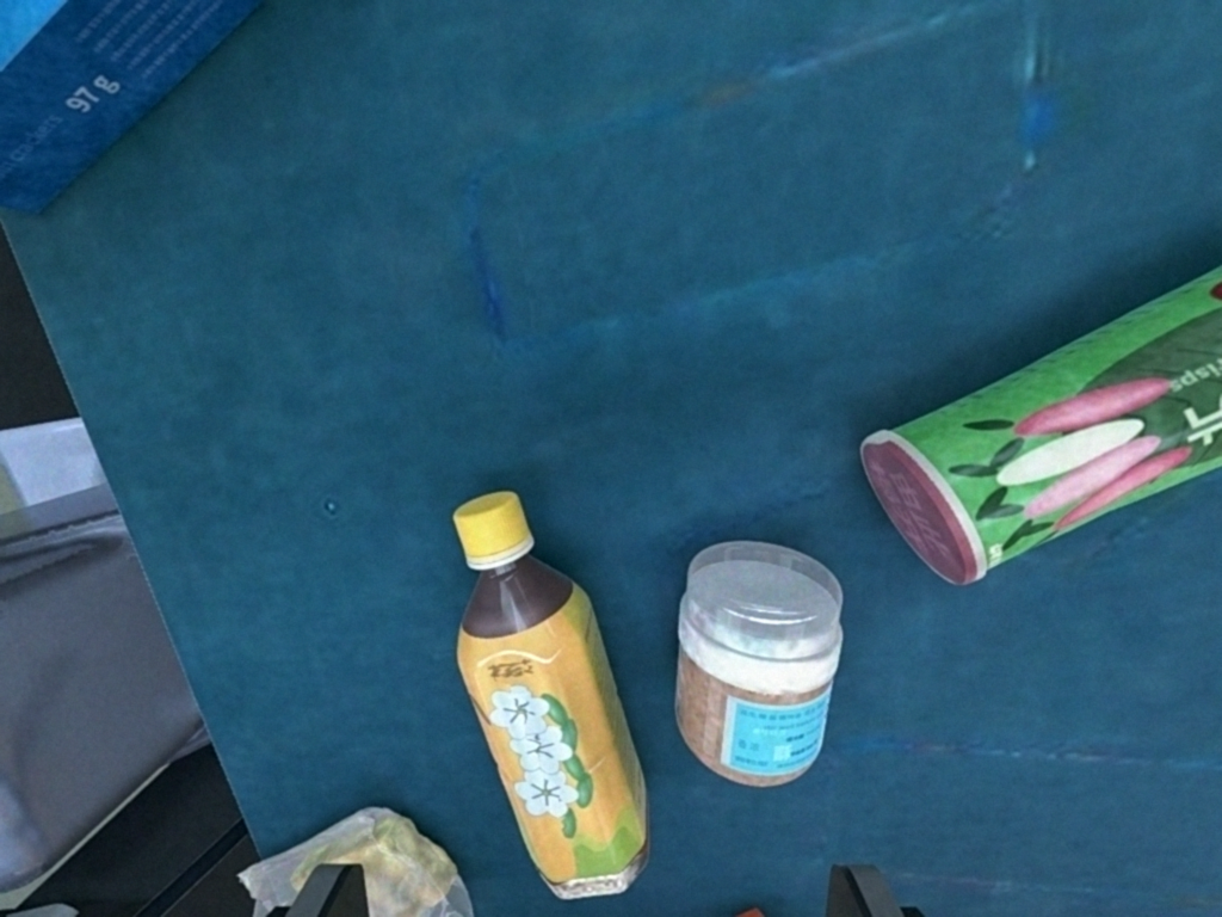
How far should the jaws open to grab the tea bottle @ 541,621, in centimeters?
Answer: 6.9
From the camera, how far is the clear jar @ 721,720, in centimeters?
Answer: 20.8
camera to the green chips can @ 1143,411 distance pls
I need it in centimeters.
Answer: 16.7
